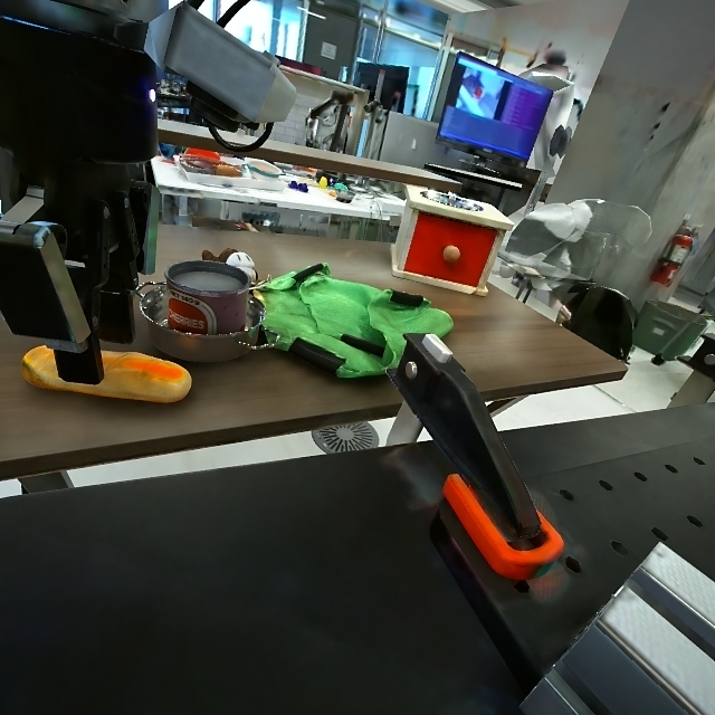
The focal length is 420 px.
Please compute the straight-line distance between point (683, 479) and the cream wooden box at (454, 256). Reply in plain English.
It comes to 432 millimetres.

Say how far the silver pot at (159, 312) is from point (354, 379). Reply in plain English.
Close to 181 millimetres.

Between point (667, 474) and point (249, 477), how far is it? Reply in plain English.
The distance is about 197 millimetres.

Please tell me the depth of point (249, 477) as seen from the camera. Reply in plain English.
Depth: 161 millimetres.

Work out how far the cream wooden box at (454, 256) is from the camera's viewpoint. Reply in plain English.
Looks like 582 millimetres.

